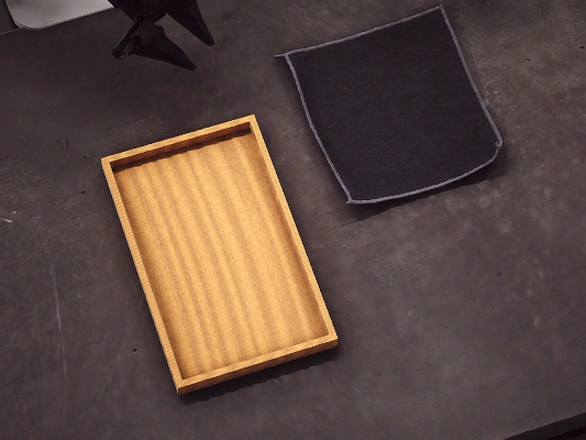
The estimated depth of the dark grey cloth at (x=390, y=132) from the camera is 2.47 m.
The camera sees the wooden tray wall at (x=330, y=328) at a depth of 2.33 m.
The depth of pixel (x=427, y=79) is 2.50 m.
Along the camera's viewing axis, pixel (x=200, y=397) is 2.32 m out.
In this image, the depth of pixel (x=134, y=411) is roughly 2.31 m.
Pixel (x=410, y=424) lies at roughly 2.31 m from the camera.
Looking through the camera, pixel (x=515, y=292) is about 2.39 m away.
